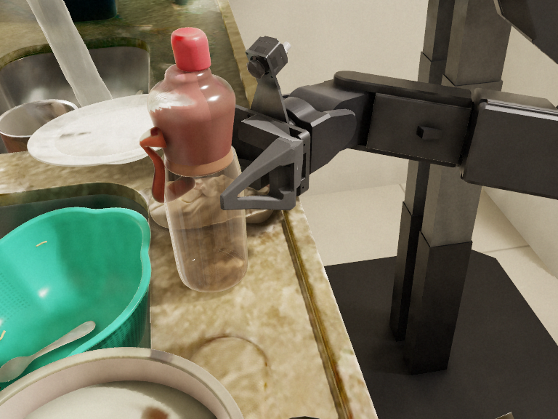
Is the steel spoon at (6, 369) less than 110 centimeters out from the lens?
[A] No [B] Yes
[B]
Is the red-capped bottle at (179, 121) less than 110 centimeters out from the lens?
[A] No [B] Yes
[B]
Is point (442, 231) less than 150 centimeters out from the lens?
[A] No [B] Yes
[B]
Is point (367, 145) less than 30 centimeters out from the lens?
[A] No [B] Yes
[A]
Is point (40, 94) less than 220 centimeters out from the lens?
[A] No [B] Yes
[B]
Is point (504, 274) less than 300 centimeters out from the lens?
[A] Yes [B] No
[A]
